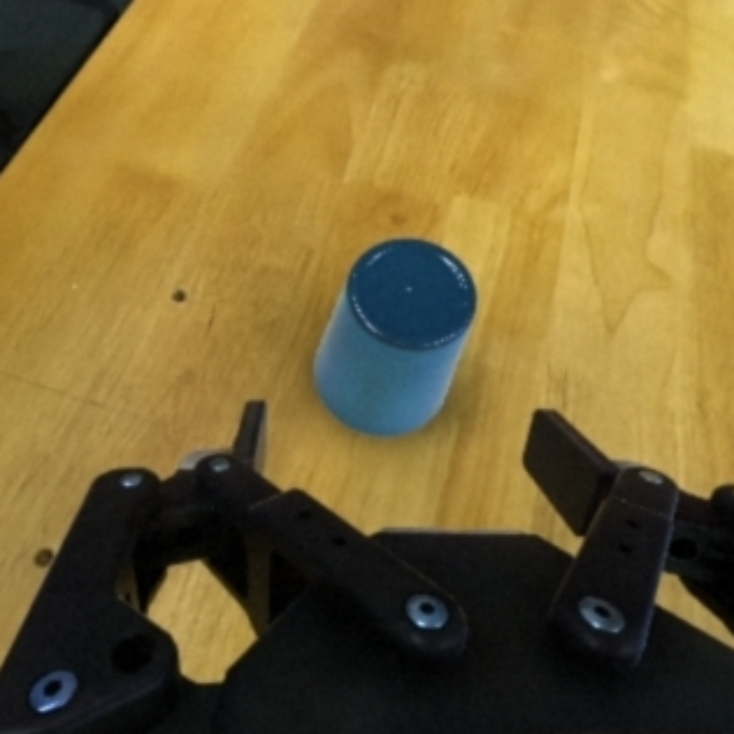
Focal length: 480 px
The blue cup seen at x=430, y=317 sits 20.4 centimetres from the camera.
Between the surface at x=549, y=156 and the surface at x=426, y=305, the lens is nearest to the surface at x=426, y=305.
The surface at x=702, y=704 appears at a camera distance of 6.8 centimetres.
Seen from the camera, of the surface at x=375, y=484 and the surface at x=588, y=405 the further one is the surface at x=588, y=405.
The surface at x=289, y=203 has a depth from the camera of 32.7 centimetres.
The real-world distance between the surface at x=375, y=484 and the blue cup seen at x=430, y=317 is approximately 9.9 centimetres.
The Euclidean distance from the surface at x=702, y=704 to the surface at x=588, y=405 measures 23.9 centimetres.
